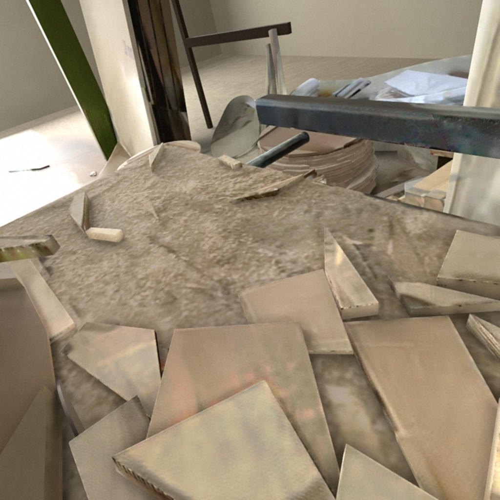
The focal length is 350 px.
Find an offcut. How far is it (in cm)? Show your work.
Location: (420, 390)
Opposite edges: (388, 423), (482, 377)
Size in the image = √((482 - 388)² + (423 - 377)²) = 105 px
Physical size ≈ 5.7 cm
Distance = focal length · physical size / size in the image = 350 · 5.7 / 105 = 19.0 cm
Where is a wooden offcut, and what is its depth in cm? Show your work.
Location: (19, 250)
Opposite edges: (29, 235), (30, 258)
Size in the image = √((30 - 29)² + (258 - 235)²) = 23 px
Physical size ≈ 1.9 cm
Distance = focal length · physical size / size in the image = 350 · 1.9 / 23 = 28.9 cm
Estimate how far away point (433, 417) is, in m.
0.172
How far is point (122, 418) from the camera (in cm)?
18.4
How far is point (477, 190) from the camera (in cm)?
65.3
